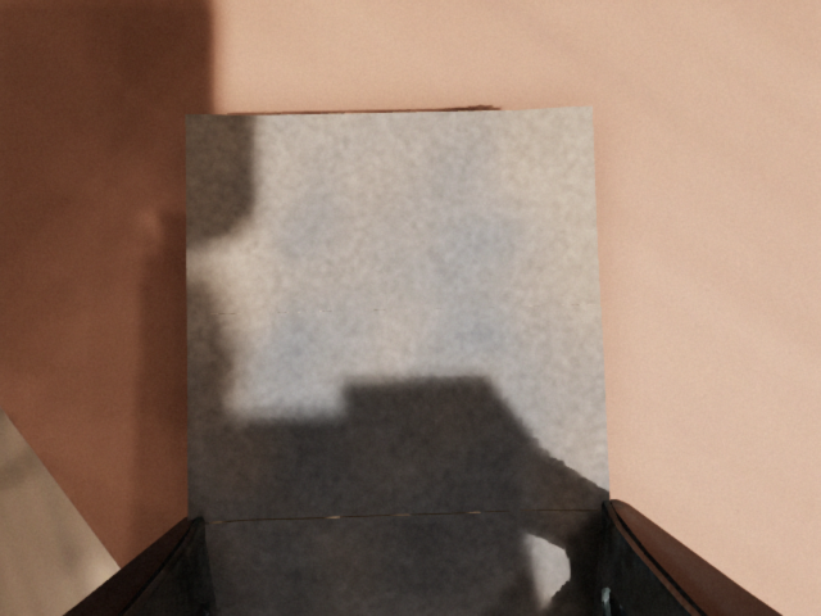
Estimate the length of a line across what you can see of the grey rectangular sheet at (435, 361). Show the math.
Physical size ≈ 6.2 cm
Endpoints: (187, 363), (604, 361)
Size in pixels = √((604 − 187)² + (363 − 361)²) = 417 px
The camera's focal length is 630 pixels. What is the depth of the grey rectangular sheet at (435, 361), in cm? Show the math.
Depth = focal length × physical size / size in pixels = 630 × 6.2 / 417 = 9.4 cm
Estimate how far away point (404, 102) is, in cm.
11.8
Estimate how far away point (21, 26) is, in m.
0.115
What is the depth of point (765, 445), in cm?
12.8
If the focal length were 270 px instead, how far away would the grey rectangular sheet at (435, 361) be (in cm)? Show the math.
Depth = focal length × physical size / size in pixels = 270 × 6.2 / 417 = 4.0 cm
